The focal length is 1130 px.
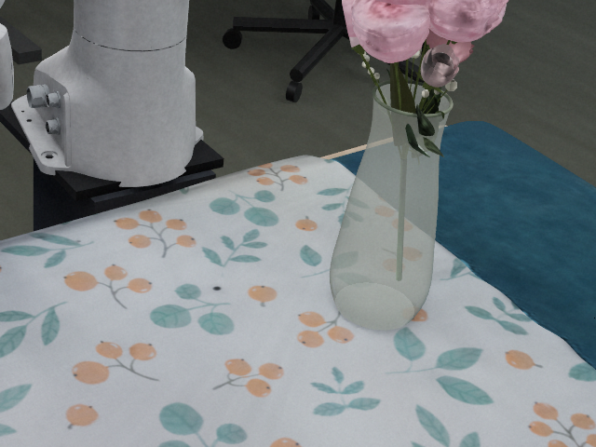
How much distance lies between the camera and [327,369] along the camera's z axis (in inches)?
36.53

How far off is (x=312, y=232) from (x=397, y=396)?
0.800 ft

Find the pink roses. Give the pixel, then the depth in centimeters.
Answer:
(379, 32), 82.2 centimeters

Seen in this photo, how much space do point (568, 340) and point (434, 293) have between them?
12.6cm

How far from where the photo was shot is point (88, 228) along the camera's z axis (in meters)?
1.062

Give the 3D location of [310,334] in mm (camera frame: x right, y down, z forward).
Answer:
(11, 95, 965)

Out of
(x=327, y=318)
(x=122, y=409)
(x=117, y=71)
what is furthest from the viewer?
(x=117, y=71)

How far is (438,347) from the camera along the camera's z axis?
97.1 centimetres

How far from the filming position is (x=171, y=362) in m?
0.910

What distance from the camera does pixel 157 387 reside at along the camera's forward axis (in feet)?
2.895

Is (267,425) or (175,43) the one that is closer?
(267,425)

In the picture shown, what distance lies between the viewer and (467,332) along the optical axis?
3.264 ft

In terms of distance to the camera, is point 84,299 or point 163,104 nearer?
point 84,299

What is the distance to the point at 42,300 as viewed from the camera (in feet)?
3.148

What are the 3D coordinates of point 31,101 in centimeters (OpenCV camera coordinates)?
(-27.6, -12.6, 117.4)

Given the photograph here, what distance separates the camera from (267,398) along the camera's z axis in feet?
2.914

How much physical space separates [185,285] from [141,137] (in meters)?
0.187

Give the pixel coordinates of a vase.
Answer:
(386, 251)

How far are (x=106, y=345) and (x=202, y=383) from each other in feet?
0.290
